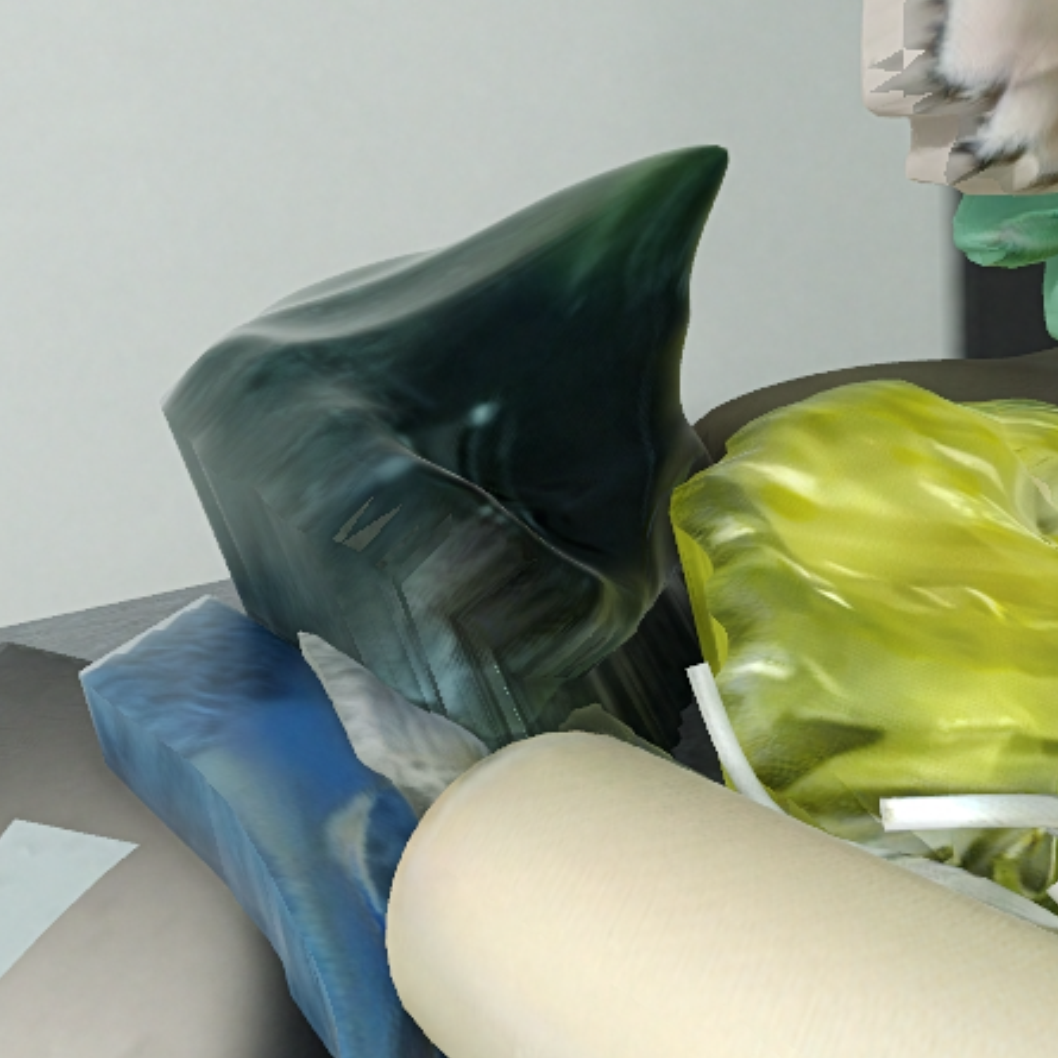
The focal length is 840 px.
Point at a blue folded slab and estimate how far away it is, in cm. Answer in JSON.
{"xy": [265, 759], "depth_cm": 19.5}
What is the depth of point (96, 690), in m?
0.255
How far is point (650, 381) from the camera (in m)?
0.252
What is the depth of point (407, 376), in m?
0.256
